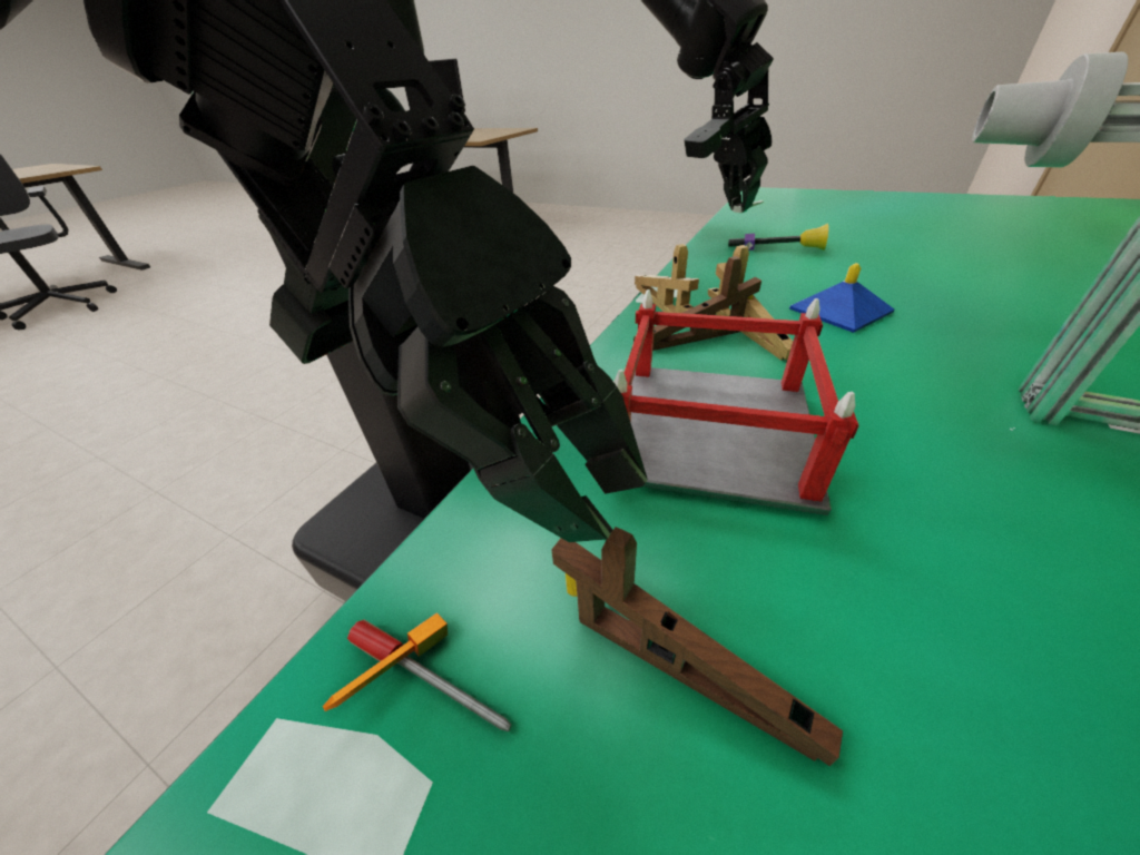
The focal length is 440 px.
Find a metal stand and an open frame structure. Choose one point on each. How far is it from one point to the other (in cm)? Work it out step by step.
Metal stand: at (1093, 342), depth ≈ 37.5 cm
Open frame structure: at (681, 435), depth ≈ 42.4 cm
Gap across the image ≈ 34.5 cm
Depth gap = 42.4 - 37.5 = 4.9 cm
Total distance = √(gap across the image² + depth gap²) = √(34.5² + 4.9²) = 34.8 cm
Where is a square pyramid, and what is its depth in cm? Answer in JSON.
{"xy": [834, 301], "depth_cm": 60.4}
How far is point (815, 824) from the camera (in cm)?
21.4
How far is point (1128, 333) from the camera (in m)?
0.362
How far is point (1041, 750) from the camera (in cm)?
23.1
